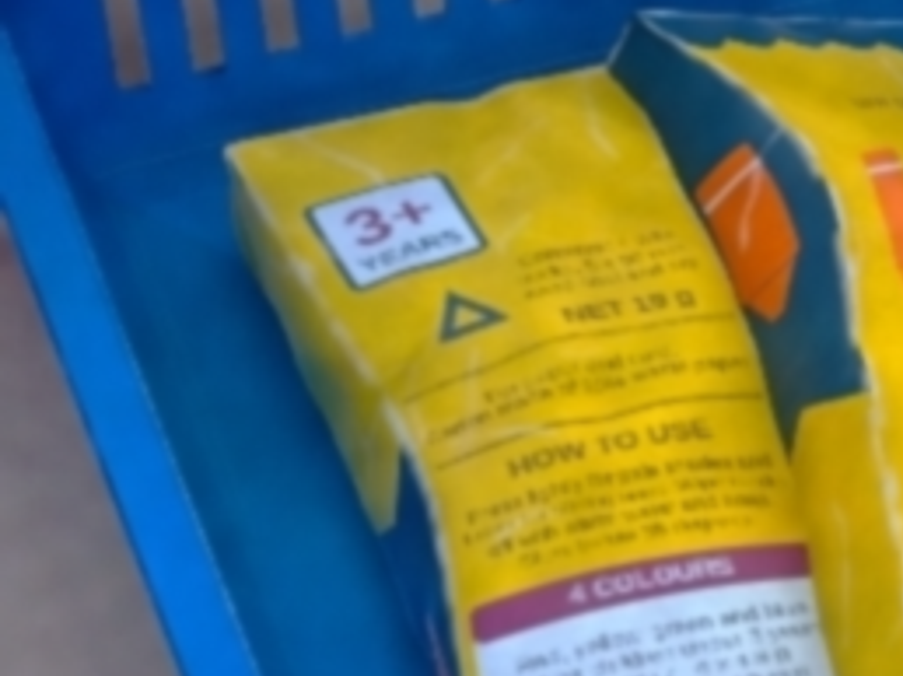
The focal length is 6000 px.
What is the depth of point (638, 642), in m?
0.488
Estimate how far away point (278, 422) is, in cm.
52.6
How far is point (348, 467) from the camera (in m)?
0.518
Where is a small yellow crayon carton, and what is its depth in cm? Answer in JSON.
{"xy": [565, 639], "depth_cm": 48.8}
